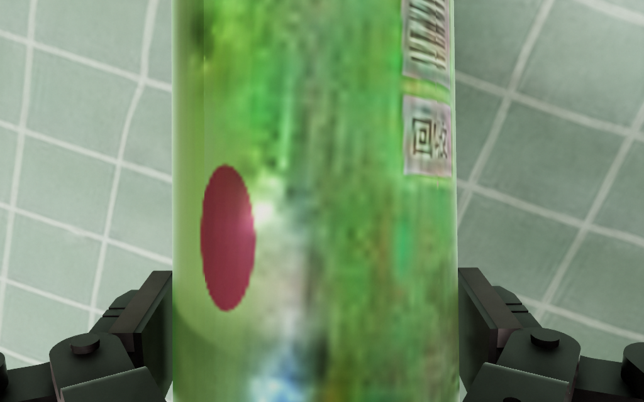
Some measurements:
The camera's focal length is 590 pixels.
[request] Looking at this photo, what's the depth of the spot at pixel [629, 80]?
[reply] 213 mm
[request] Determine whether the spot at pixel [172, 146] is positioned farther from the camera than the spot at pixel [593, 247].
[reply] No
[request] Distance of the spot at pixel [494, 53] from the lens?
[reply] 216 mm
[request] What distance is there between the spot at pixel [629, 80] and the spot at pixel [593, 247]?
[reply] 67 mm
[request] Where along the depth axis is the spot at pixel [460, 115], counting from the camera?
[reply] 227 mm
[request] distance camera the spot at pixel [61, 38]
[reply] 239 mm
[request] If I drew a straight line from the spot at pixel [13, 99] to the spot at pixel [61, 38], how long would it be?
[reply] 37 mm
